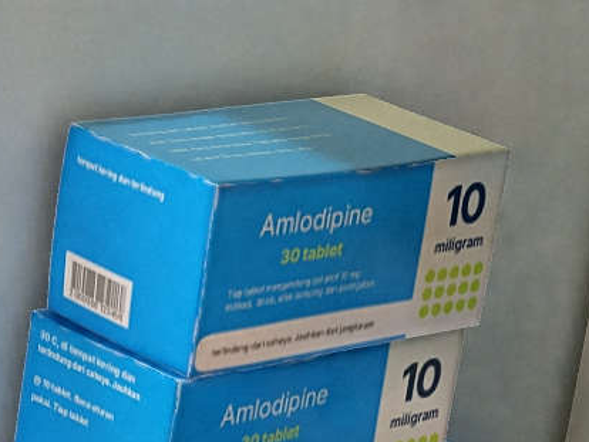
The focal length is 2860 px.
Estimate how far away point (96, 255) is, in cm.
56.2
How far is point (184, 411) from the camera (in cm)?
55.3
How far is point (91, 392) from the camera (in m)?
0.57
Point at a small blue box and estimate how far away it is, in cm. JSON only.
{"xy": [229, 236], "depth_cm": 54.4}
